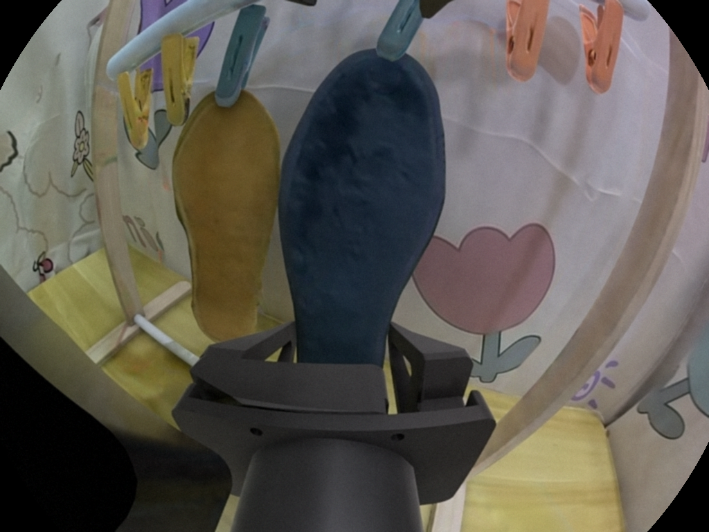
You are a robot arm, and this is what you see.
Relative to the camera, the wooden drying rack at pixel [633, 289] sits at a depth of 0.083 m.
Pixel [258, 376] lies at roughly 0.083 m from the camera.
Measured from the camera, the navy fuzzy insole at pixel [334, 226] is 0.137 m away.
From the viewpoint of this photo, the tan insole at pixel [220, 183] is 0.147 m away.
